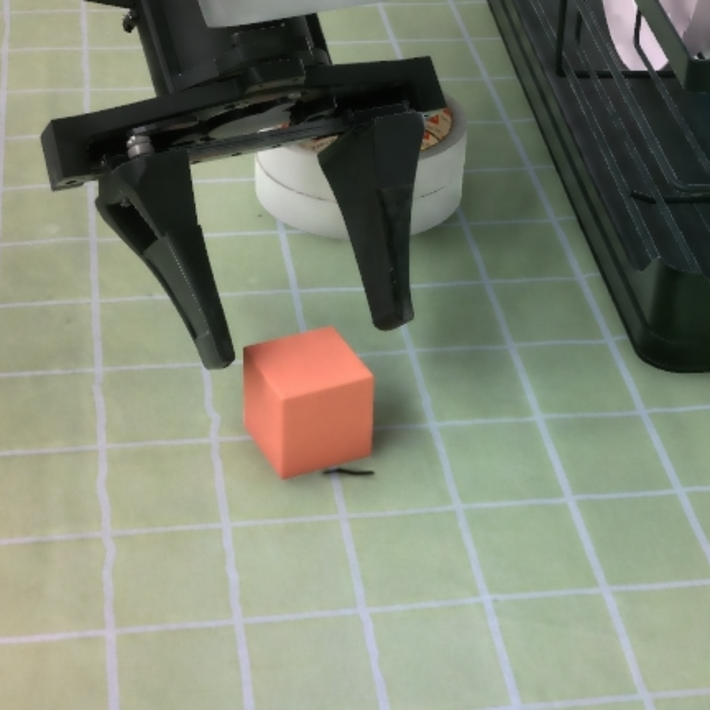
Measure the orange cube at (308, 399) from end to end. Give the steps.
Real size ≈ 4.8 cm
Edge pixels: (293, 335), (324, 468)
Size in pixels = √((324 - 293)² + (468 - 335)²) = 137 px
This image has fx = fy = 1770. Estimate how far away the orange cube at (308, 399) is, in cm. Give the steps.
Distance = focal length · real size / size in pixels = 1770 · 4.8 / 137 = 62.0 cm
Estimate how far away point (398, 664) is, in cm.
53.8
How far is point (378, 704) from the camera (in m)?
0.524
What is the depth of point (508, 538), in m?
0.590
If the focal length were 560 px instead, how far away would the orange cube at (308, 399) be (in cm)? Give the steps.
Distance = focal length · real size / size in pixels = 560 · 4.8 / 137 = 19.6 cm
